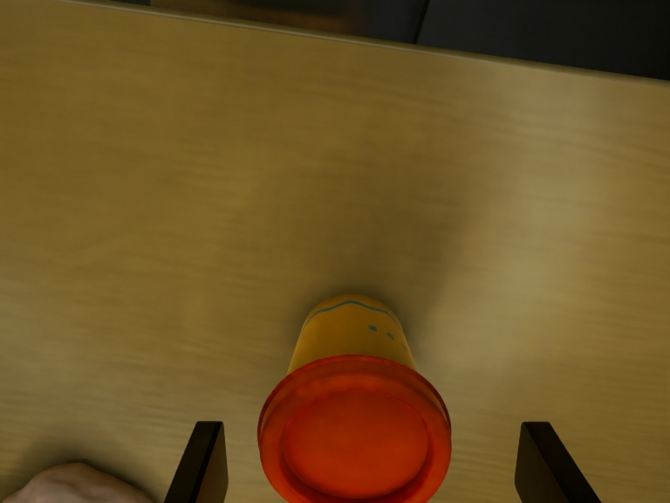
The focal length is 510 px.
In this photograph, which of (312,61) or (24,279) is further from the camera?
(24,279)

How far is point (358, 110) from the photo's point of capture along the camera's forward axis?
0.16 meters

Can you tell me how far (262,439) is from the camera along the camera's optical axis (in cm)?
12.9

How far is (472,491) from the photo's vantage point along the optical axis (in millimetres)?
205

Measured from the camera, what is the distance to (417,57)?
15.2 cm

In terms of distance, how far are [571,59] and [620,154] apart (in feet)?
0.40

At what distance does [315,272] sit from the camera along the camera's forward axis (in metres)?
0.17

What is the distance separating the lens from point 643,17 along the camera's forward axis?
25.3 cm

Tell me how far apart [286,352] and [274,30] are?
10.8 centimetres

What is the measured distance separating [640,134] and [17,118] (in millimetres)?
195

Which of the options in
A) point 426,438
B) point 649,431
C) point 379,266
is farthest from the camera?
point 649,431

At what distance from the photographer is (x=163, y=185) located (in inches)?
6.45

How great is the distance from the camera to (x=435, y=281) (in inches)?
6.91

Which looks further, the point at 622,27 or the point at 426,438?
the point at 622,27

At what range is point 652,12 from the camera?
0.25 meters

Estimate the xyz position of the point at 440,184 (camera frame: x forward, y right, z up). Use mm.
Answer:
(164, 34, 22)

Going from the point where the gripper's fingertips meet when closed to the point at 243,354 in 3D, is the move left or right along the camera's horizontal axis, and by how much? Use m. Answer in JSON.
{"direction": "left", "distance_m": 0.043}

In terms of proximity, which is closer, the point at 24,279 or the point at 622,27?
the point at 24,279

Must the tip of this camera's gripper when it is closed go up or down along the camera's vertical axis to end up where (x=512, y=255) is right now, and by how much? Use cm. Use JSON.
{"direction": "up", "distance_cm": 4.9}

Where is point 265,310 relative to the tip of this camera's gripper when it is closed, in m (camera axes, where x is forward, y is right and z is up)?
(0.033, -0.034, 0.030)

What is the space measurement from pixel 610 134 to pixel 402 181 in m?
0.07

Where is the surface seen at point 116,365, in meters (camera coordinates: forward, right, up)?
(0.185, -0.080, -0.042)

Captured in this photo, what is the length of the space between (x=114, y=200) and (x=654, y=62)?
10.52 inches

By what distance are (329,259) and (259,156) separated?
0.04 meters

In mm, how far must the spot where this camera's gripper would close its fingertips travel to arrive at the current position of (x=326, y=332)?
30

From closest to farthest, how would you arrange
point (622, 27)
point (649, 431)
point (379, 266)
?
point (379, 266), point (649, 431), point (622, 27)

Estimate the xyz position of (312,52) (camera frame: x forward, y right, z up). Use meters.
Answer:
(0.151, -0.007, 0.059)
